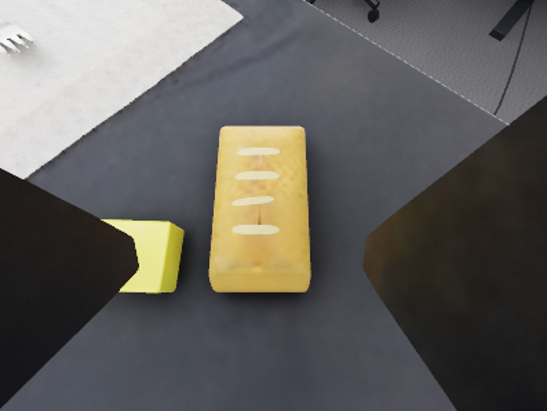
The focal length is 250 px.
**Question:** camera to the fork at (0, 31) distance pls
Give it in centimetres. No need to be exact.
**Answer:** Its depth is about 19 cm.

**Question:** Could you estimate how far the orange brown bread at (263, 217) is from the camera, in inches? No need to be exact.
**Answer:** The camera is 5 in from the orange brown bread at (263, 217).

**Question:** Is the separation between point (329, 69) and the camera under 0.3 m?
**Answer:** yes

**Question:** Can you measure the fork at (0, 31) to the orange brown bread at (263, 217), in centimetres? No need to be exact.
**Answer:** The distance is about 25 cm.

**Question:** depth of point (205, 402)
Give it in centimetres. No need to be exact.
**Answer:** Its depth is about 12 cm.

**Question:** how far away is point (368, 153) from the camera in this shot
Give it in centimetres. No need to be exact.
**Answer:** Close to 16 cm.

